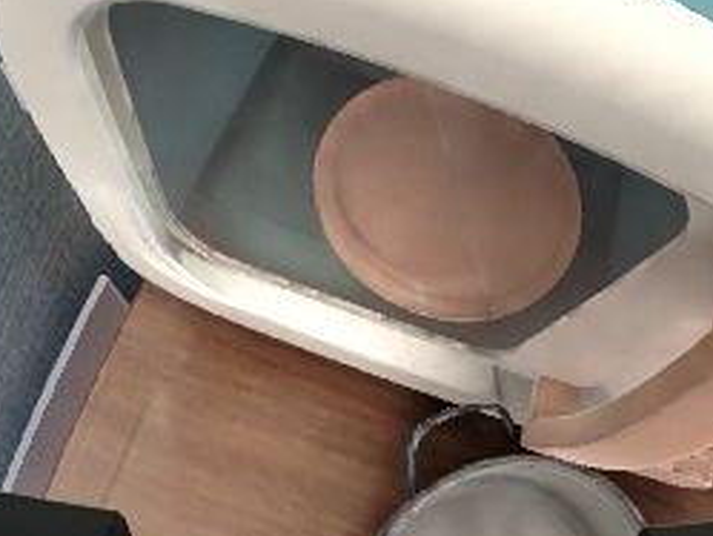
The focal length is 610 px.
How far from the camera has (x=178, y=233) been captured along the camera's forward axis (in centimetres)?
16.6

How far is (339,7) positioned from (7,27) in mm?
57

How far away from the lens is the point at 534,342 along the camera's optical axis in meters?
0.151

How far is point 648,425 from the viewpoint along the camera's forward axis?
9.7 cm

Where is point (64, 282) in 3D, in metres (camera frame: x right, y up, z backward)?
(-0.135, -0.005, -0.259)

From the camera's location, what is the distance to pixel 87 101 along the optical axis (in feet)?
0.308

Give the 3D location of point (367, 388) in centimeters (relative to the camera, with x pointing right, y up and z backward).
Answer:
(0.4, -3.9, -19.6)

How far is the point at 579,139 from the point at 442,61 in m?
0.018

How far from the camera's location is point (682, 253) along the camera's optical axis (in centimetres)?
9.3

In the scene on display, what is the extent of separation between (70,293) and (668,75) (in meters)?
0.270

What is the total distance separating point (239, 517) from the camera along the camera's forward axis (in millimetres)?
176

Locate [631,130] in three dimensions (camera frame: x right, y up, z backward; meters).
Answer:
(0.029, 0.015, -0.060)

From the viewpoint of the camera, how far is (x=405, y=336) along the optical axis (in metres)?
0.179

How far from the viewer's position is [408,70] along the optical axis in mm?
65

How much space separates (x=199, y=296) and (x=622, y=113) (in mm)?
146

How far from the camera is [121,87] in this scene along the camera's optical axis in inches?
4.16
